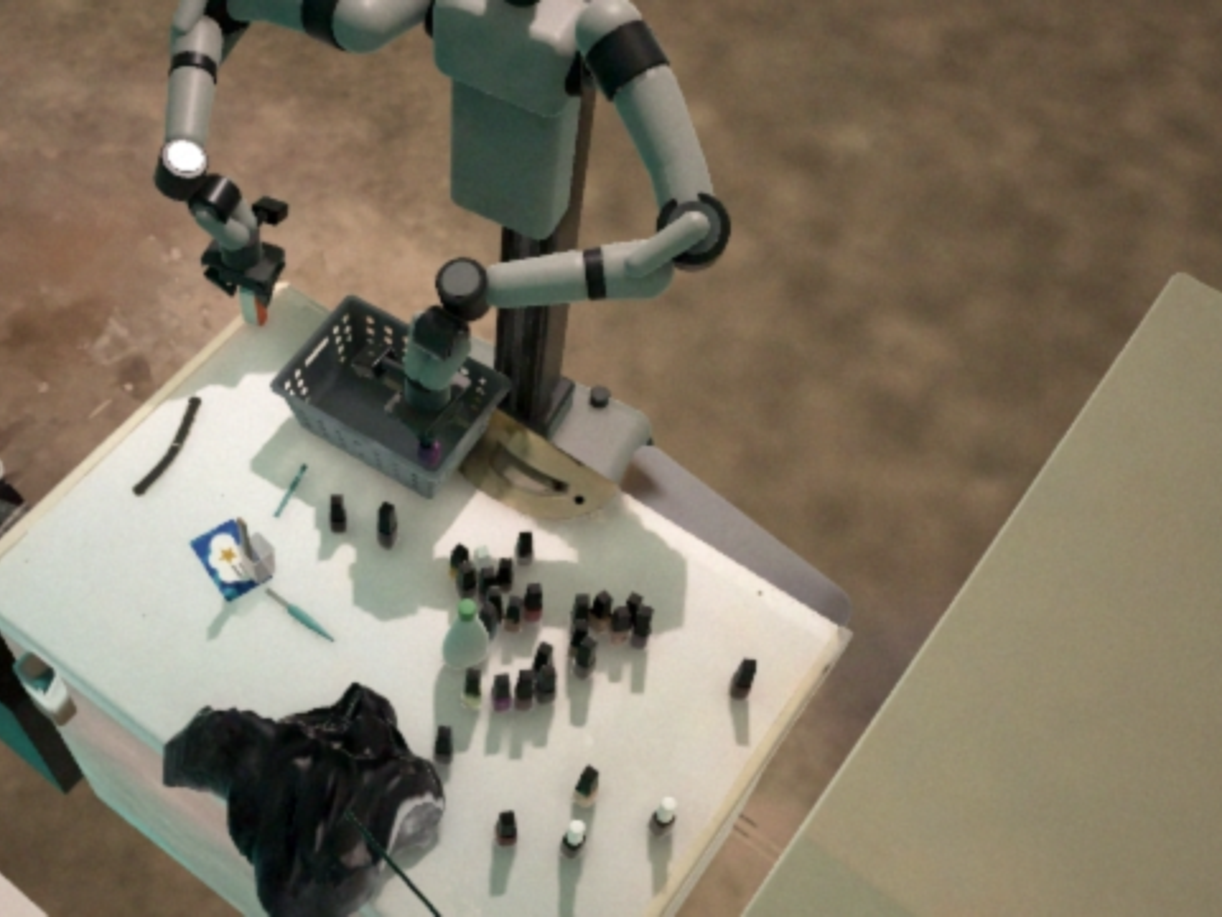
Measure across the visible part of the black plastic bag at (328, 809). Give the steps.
Actual size ≈ 24.7 cm
Opposite edges: (251, 710), (381, 876)
Size in the image = sqrt((381 - 251)^2 + (876 - 710)^2) = 211 px
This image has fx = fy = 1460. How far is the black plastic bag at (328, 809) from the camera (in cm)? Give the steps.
Distance = focal length * actual size / size in the image = 1460 * 24.7 / 211 = 170.9 cm
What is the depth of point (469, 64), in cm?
190.6
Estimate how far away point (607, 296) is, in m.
1.75
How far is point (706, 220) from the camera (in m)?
1.70
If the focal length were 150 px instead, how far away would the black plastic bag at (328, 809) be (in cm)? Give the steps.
Distance = focal length * actual size / size in the image = 150 * 24.7 / 211 = 17.6 cm
